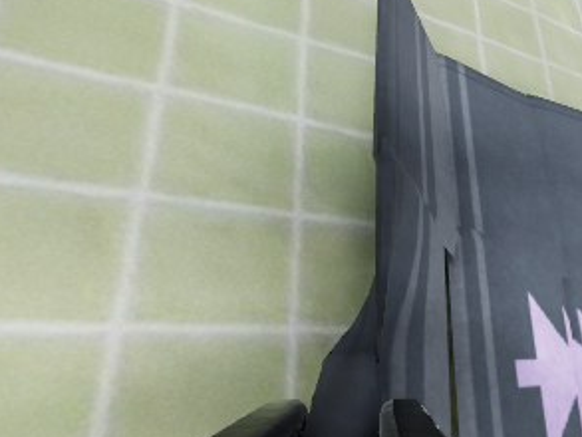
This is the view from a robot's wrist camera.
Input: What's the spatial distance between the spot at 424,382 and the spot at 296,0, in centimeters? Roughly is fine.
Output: 16cm.
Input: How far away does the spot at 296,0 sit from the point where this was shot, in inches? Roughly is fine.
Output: 7in.
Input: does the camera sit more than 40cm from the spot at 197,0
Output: No.
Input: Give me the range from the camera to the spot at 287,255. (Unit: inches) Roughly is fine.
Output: 5in.
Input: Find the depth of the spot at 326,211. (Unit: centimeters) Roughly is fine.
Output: 15cm.
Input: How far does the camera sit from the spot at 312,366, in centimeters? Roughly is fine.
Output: 13cm.
